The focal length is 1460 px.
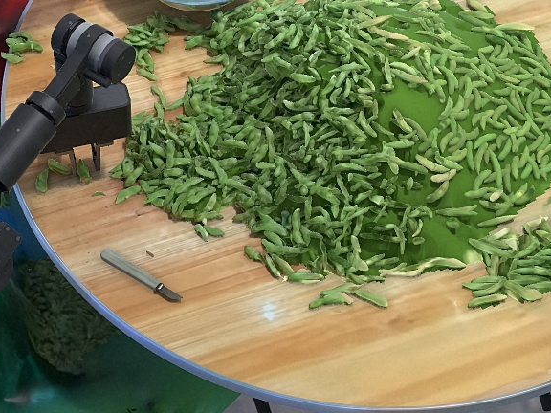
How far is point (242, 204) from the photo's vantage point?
2.140 meters

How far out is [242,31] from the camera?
7.575ft

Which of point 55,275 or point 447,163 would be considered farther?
point 55,275

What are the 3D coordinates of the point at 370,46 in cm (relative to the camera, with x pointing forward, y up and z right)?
(212.7, 23.4, 13.9)

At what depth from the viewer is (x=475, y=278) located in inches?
82.38

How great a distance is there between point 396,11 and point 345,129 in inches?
11.03

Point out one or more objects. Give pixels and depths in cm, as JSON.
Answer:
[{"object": "small knife", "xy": [133, 269], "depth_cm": 207.9}]

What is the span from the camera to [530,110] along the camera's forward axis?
225.9 cm

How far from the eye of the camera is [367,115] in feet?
6.873

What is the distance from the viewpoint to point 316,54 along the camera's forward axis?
211.4 cm

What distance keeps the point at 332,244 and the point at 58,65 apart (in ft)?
1.525

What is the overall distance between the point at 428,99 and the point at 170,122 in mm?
394

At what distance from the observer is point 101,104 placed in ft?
6.771

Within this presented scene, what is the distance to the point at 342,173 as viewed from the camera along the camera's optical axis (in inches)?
82.11

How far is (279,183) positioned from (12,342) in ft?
1.487

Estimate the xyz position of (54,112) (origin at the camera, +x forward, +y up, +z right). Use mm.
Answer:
(1881, 121, -285)

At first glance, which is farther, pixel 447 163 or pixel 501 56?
pixel 501 56

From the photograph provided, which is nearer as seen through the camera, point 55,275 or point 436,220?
point 436,220
